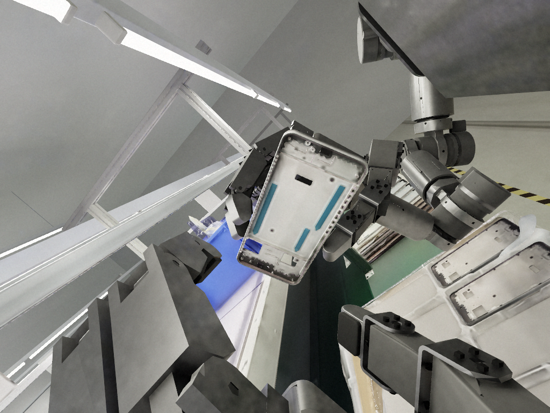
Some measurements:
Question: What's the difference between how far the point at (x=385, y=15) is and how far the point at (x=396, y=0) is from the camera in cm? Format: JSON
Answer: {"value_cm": 5.6}

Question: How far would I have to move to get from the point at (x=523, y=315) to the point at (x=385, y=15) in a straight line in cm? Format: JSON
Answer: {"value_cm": 45.4}

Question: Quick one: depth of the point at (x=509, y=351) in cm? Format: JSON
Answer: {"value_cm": 39.4}

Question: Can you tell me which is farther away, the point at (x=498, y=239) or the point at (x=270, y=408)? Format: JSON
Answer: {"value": "point at (x=498, y=239)"}

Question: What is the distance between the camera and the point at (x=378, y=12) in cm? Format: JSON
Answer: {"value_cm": 38.1}

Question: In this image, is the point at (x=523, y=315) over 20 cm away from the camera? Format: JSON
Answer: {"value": true}

